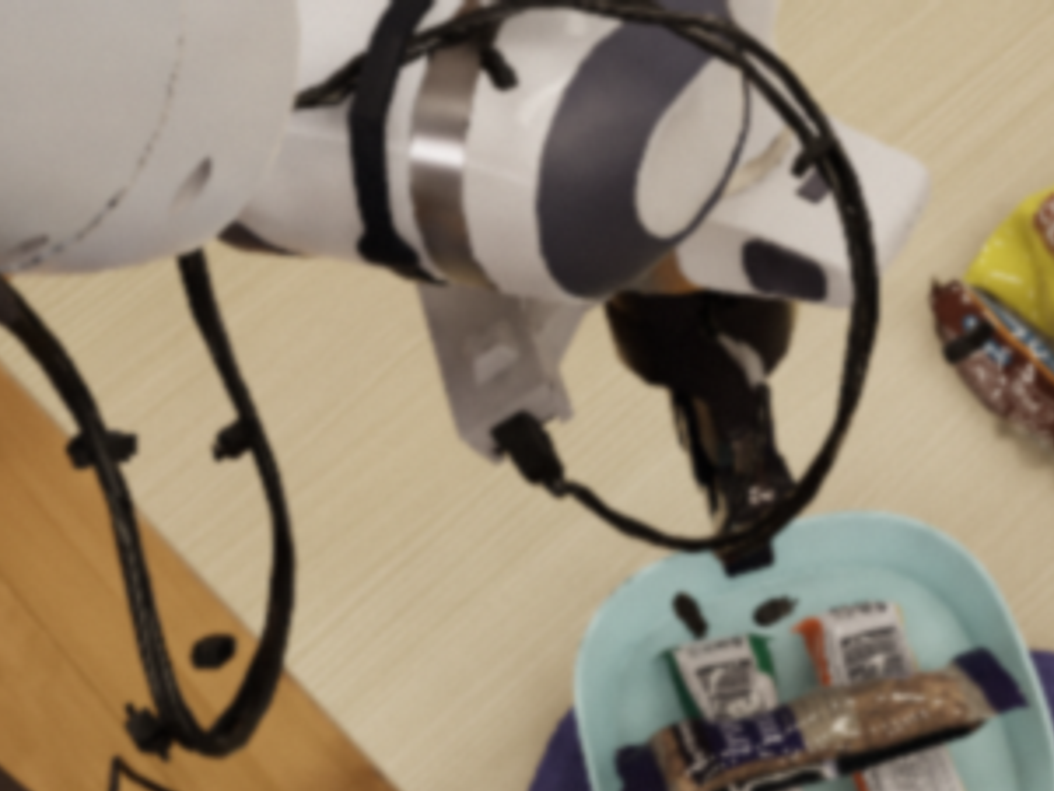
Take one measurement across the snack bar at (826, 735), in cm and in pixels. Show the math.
Physical size ≈ 16.0 cm
Opposite edges: (623, 785), (1018, 689)
Size in pixels = √((1018 − 623)² + (785 − 689)²) = 406 px
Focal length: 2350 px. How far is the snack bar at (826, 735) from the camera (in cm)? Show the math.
Distance from the camera = focal length × physical size / size in pixels = 2350 × 16.0 / 406 = 92.6 cm
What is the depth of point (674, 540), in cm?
77.6
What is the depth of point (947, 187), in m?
1.200
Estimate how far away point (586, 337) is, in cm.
119.6
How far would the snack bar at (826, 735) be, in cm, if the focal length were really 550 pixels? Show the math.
Distance from the camera = focal length × physical size / size in pixels = 550 × 16.0 / 406 = 21.7 cm
